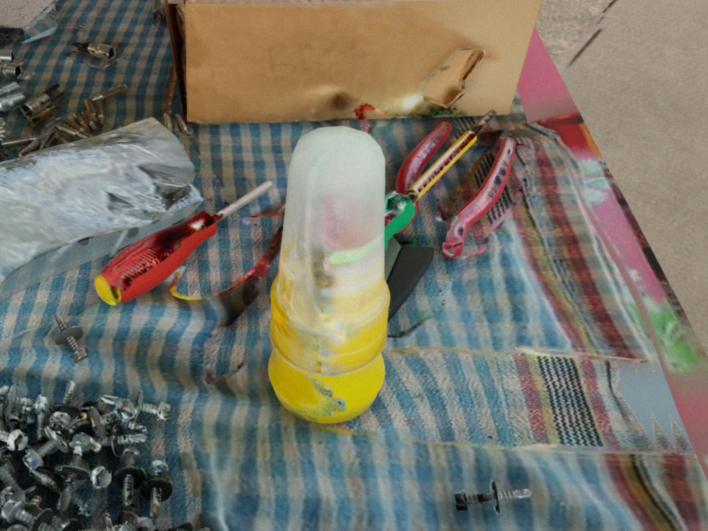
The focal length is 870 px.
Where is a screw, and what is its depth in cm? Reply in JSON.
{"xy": [35, 458], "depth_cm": 34.9}
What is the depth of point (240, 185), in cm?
52.0
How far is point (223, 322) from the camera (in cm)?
43.5
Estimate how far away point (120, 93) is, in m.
0.592
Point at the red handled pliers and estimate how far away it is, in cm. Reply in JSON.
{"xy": [466, 219], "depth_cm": 48.3}
